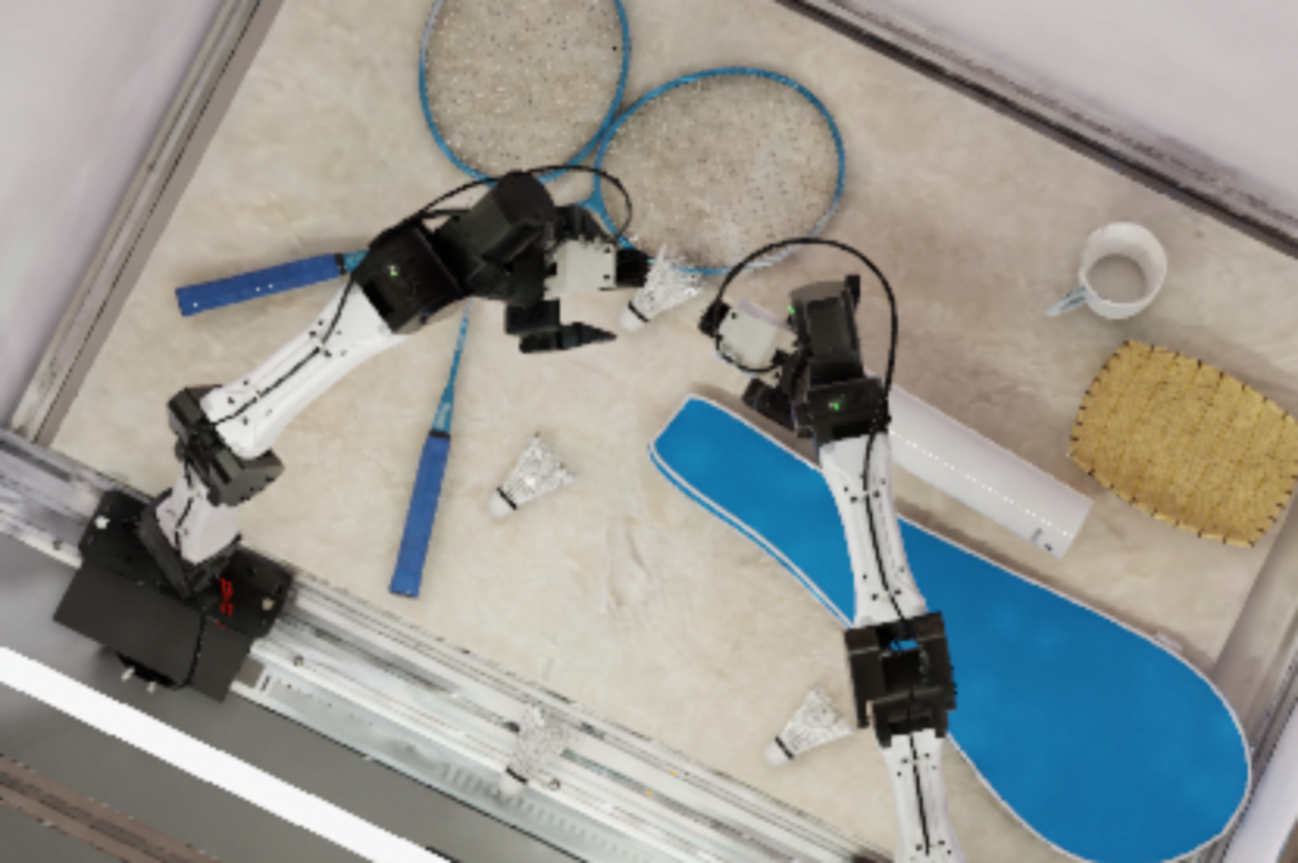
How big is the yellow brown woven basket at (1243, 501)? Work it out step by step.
Physical span ≈ 21.9 cm
Opposite edges: (1085, 392), (1287, 493)
Span in the image = sqrt((1287 - 1085)^2 + (493 - 392)^2) = 226 px
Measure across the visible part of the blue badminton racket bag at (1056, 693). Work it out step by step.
Physical span ≈ 21.3 cm
Opposite edges: (1004, 809), (1095, 609)
Span in the image = sqrt((1095 - 1004)^2 + (809 - 609)^2) = 220 px
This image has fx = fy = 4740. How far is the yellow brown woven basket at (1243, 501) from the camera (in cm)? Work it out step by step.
Distance = focal length * physical span / span in the image = 4740 * 21.9 / 226 = 459.3 cm
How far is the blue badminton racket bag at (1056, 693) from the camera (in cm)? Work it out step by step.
Distance = focal length * physical span / span in the image = 4740 * 21.3 / 220 = 458.9 cm
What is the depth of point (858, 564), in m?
4.220
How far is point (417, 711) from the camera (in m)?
4.553
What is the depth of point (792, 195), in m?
4.630
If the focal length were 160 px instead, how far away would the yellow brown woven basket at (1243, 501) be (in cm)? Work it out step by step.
Distance = focal length * physical span / span in the image = 160 * 21.9 / 226 = 15.5 cm
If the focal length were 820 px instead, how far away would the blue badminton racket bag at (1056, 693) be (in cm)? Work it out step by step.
Distance = focal length * physical span / span in the image = 820 * 21.3 / 220 = 79.4 cm
